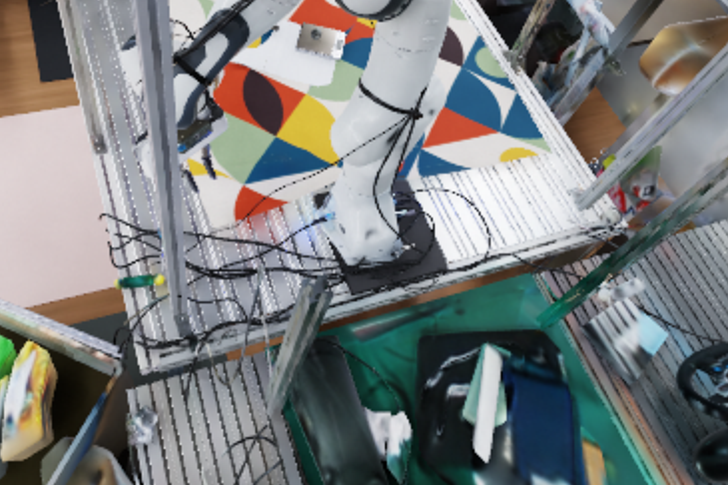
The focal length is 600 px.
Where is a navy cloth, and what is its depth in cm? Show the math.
Position in the image: (517, 452)
Edges: (417, 430), (574, 424)
Span in pixels = √((574 − 417)² + (430 − 424)²) = 157 px
Physical span ≈ 33.8 cm
Depth = focal length × physical span / span in pixels = 600 × 33.8 / 157 = 129.2 cm
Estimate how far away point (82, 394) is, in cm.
129.3
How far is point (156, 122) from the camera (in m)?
0.671
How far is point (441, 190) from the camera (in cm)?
145.2
